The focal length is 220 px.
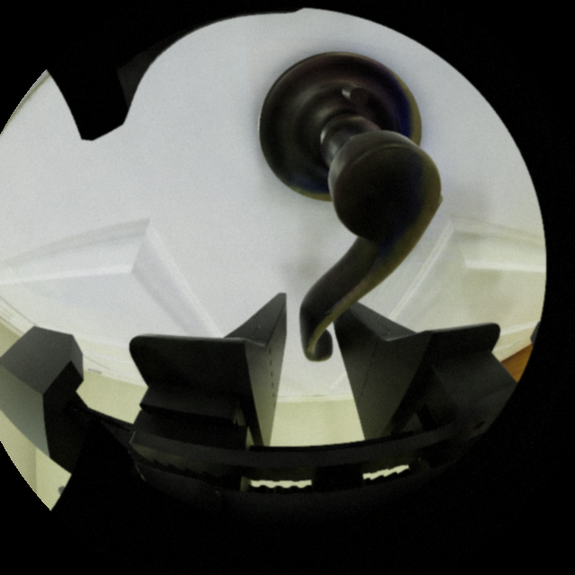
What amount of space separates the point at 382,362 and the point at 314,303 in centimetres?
3.2

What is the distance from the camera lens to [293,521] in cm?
1.4

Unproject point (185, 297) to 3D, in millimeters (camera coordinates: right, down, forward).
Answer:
(-94, 9, 192)

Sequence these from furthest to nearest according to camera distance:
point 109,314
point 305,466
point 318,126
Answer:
point 109,314, point 318,126, point 305,466

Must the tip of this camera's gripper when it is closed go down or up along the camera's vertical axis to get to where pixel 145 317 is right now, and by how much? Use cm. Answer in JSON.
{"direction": "down", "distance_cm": 2.5}

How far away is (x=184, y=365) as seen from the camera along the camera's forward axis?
42mm

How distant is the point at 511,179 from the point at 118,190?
0.219 metres

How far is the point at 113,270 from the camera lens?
0.146 meters

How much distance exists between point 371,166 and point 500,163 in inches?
4.40

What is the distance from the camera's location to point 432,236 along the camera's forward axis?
11.6cm

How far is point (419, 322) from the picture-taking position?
219 millimetres

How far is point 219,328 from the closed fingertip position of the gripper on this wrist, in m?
0.140

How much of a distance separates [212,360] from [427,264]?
161 millimetres

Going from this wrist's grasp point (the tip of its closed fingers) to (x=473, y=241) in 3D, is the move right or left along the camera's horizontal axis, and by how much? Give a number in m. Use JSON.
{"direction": "right", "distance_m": 0.129}

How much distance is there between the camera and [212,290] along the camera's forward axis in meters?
0.166

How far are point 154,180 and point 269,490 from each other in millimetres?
129

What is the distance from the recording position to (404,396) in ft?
0.159

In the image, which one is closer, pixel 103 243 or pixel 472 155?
pixel 472 155

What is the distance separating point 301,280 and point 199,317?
0.427 ft

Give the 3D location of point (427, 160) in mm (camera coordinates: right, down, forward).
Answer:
(26, -24, 31)

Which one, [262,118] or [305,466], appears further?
[262,118]

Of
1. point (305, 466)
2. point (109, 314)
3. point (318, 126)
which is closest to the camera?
point (305, 466)

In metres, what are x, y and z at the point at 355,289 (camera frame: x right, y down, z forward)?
(0.020, 0.001, 0.063)

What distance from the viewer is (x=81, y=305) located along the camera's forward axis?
0.647 ft

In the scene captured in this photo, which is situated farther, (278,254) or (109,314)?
(109,314)

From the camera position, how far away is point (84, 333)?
1.031ft

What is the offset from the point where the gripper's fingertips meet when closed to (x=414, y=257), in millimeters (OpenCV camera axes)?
(74, -28, 17)
